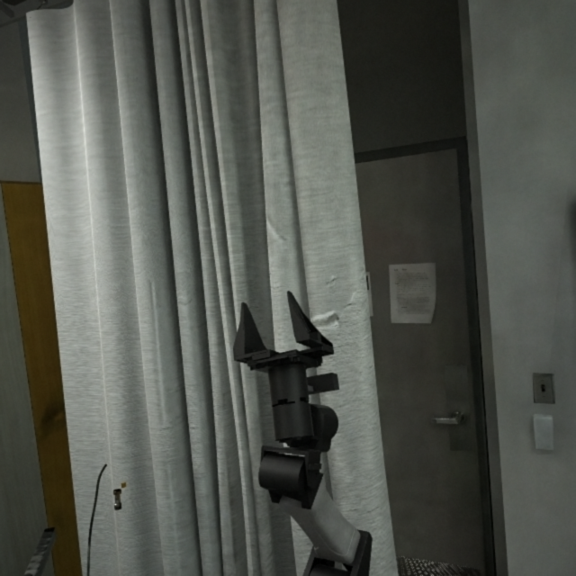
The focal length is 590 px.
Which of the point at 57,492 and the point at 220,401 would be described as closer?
the point at 220,401

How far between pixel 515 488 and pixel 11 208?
2137mm

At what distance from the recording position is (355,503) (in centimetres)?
119.4

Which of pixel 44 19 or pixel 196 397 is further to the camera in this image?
pixel 44 19

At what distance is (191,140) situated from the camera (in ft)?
4.10

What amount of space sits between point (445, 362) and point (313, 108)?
1806 millimetres

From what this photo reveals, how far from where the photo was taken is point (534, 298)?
209.6 cm

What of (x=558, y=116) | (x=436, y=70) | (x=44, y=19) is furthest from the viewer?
(x=436, y=70)

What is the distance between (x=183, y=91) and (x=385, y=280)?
5.397 ft

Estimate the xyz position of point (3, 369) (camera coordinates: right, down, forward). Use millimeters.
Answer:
(-1005, 287, 2069)

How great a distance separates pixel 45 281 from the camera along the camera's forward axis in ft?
7.38

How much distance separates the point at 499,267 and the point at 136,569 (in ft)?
5.08

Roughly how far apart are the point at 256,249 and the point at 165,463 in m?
0.51

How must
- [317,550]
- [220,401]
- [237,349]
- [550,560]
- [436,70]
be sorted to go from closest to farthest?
[237,349]
[317,550]
[220,401]
[550,560]
[436,70]

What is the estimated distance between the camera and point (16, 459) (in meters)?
2.10

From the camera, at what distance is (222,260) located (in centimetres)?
122.5

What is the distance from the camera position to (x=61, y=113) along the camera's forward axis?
56.73 inches

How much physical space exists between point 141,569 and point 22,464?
37.39 inches

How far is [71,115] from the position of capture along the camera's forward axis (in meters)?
1.44

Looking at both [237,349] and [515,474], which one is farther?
[515,474]

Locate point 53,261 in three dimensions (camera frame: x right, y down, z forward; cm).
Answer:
(-58.6, -6.6, 146.6)

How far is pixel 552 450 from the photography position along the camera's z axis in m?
2.11

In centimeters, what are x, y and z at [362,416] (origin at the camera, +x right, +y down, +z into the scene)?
(15.0, 26.0, 118.8)
